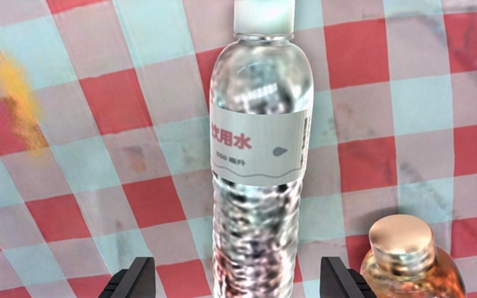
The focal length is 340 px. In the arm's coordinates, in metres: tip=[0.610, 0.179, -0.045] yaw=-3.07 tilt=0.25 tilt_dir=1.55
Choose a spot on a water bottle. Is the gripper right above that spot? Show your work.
Water bottle: at (252, 172)
Where the gripper would land: (240, 211)
Gap right in the picture: about 0.007 m
Gap up in the picture: about 0.028 m
Picture right, in the arm's axes = (cos(yaw), sin(yaw)) = (cos(-3.07), sin(-3.07)) = (-0.997, -0.072)
Picture up, in the arm's axes = (-sin(yaw), cos(yaw)) = (0.072, -0.997)
Move = gap right * picture right + gap up * picture up = 0.007 * (-0.997, -0.072) + 0.028 * (0.072, -0.997) = (-0.005, -0.028) m
Goal = tip + move = (0.610, 0.179) + (-0.005, -0.028) = (0.605, 0.151) m
Distance to move = sqrt((-0.005)^2 + (-0.028)^2) = 0.028 m
Lined up (within 0.02 m)? 0.028 >= 0.02, so no
